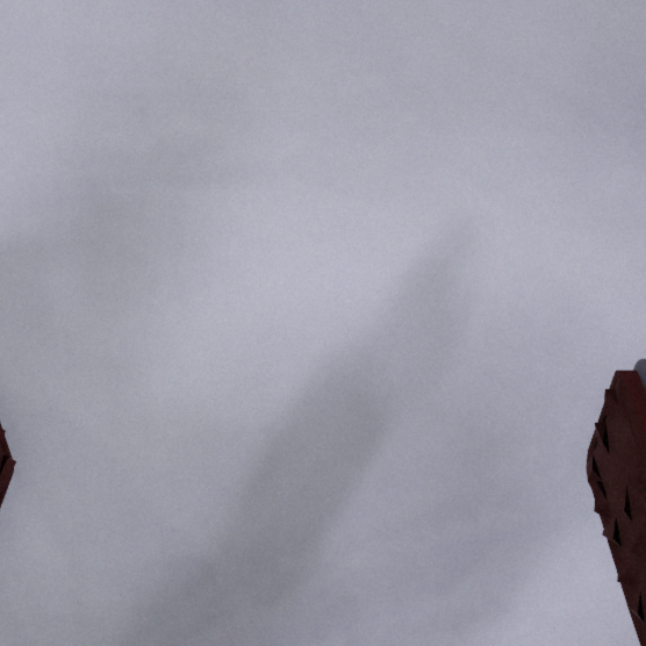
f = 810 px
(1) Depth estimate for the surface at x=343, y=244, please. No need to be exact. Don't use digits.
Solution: Fourteen centimetres
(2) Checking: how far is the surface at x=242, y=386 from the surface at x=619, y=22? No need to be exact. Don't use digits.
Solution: Nine centimetres
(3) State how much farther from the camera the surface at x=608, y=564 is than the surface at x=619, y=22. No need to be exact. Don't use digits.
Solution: Three centimetres
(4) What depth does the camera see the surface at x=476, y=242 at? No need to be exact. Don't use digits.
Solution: Fourteen centimetres
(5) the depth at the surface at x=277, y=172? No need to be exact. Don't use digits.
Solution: Fourteen centimetres
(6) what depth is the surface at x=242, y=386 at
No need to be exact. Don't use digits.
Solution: Fourteen centimetres
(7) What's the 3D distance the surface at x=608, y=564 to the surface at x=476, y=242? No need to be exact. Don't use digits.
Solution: Seven centimetres
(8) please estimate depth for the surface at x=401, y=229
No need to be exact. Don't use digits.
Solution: Fourteen centimetres
